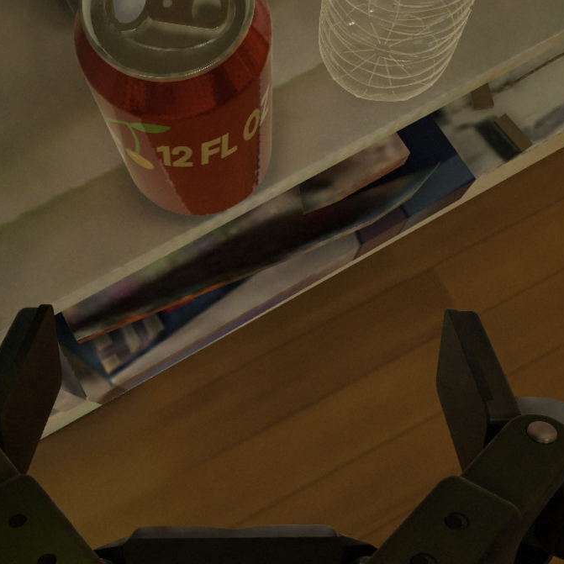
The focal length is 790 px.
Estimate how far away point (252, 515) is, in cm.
65.8
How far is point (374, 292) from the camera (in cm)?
71.2
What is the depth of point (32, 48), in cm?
37.5
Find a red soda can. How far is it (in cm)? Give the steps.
Pixel: (211, 148)
Edge pixels: (81, 70), (272, 70)
Apparent span = 272 - 81 = 191 px
Real span ≈ 6.1 cm
Distance from the camera = focal length · real span / apparent span = 790 · 6.1 / 191 = 25.2 cm
